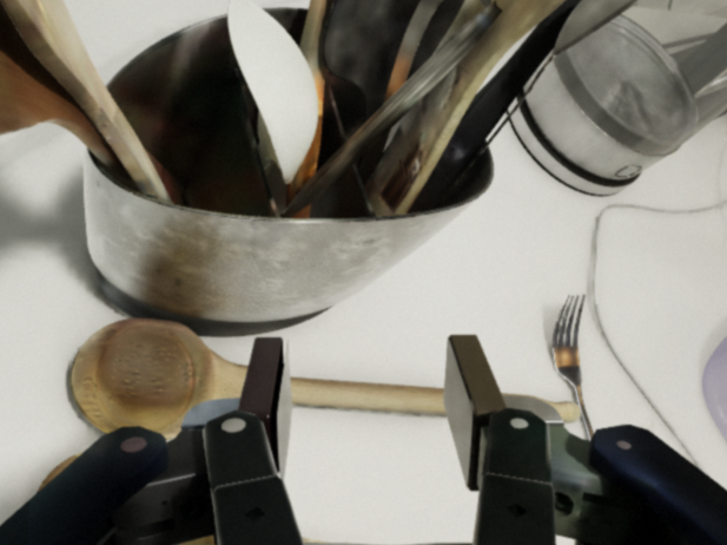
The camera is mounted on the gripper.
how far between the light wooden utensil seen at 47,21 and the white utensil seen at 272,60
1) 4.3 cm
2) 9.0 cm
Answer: 2) 9.0 cm
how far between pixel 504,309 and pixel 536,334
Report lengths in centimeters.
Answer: 3.2 cm
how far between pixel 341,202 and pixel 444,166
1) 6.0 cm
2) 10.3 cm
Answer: 1) 6.0 cm
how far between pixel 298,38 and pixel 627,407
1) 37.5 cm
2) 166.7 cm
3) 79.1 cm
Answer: 1) 37.5 cm
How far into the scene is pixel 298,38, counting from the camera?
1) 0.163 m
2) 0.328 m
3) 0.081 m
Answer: 2) 0.328 m
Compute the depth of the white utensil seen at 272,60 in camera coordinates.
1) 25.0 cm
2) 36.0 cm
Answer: 1) 25.0 cm
